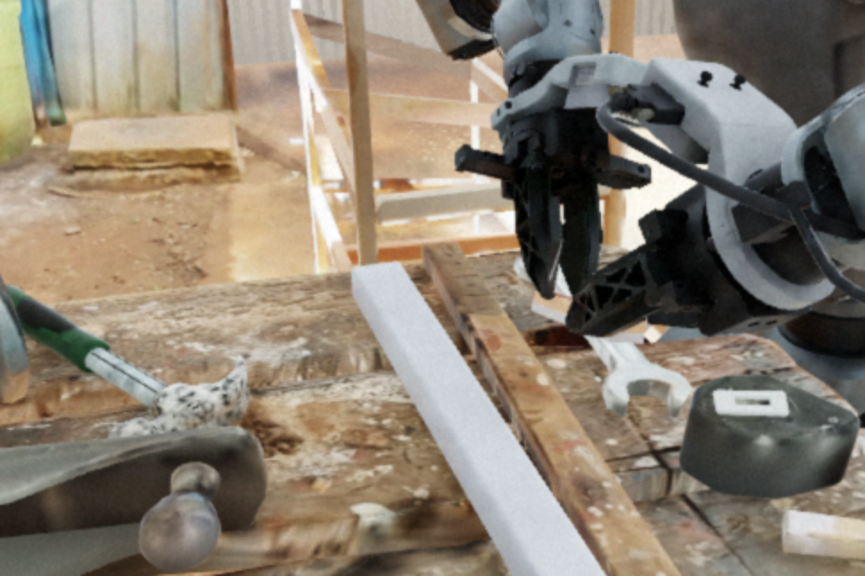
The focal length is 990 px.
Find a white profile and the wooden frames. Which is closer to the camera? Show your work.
White profile: pixel (530, 516), depth ≈ 47.3 cm
Wooden frames: pixel (478, 195), depth ≈ 157.8 cm
Comparison: 47.3 < 157.8
Answer: white profile
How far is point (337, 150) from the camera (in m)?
1.741
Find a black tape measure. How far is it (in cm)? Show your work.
Position in the image: (730, 418)
Edges: (686, 421), (850, 458)
Size in the image = √((850 - 686)² + (458 - 421)²) = 168 px
True size ≈ 8.5 cm
Depth = focal length · true size / size in the image = 990 · 8.5 / 168 = 50.1 cm
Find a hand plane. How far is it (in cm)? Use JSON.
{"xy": [68, 518], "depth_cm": 49.3}
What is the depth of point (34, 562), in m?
0.476
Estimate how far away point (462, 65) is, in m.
2.380
